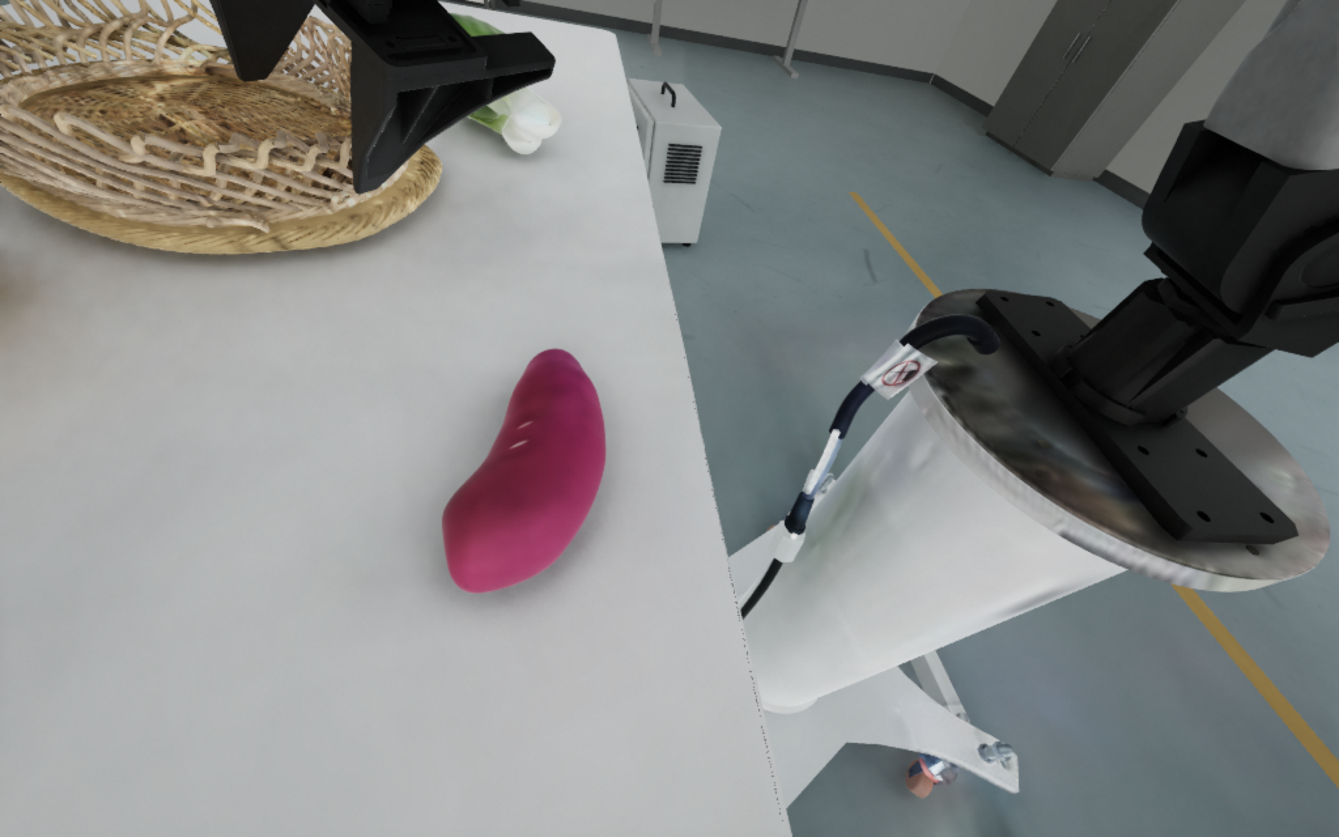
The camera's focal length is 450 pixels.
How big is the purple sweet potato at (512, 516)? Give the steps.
Real span ≈ 8.7 cm
Endpoints: (469, 592), (591, 382)
Span in pixels = √((591 − 469)² + (592 − 382)²) = 243 px
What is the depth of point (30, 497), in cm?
15.2
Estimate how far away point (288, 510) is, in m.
0.162
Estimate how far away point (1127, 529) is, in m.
0.219
